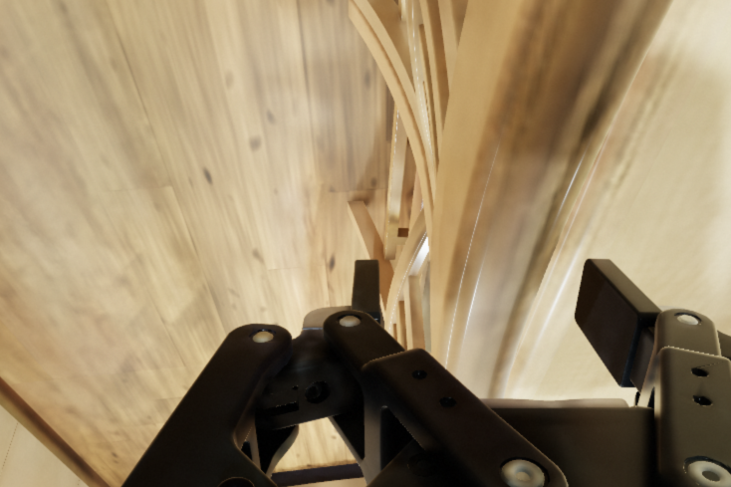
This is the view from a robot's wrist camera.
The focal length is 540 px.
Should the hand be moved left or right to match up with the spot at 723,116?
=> right
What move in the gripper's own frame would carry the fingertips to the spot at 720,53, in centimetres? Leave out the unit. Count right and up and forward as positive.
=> (10.2, 6.2, 7.6)
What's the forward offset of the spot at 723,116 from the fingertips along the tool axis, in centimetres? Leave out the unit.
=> 8.8
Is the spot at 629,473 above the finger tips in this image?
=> no
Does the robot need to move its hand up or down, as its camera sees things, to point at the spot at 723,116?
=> up
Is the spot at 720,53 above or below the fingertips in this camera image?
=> above
